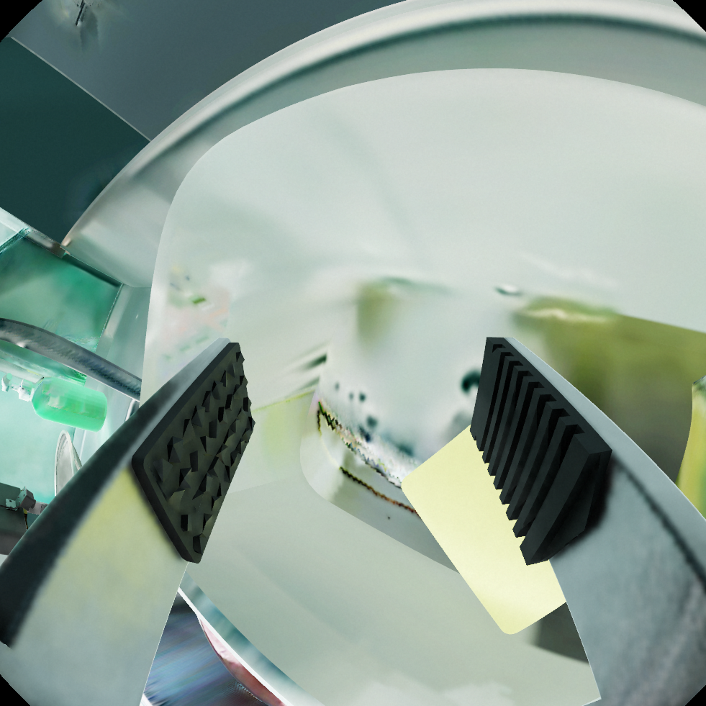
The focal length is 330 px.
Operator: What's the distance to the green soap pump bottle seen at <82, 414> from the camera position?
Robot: approximately 15.3 inches
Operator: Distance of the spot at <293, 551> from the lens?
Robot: approximately 5.0 inches
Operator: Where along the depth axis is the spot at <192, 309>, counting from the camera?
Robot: approximately 5.0 inches
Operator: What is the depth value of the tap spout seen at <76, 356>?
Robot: approximately 6.0 inches
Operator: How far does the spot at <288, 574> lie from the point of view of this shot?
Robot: approximately 4.4 inches
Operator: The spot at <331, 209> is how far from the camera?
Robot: approximately 5.2 inches
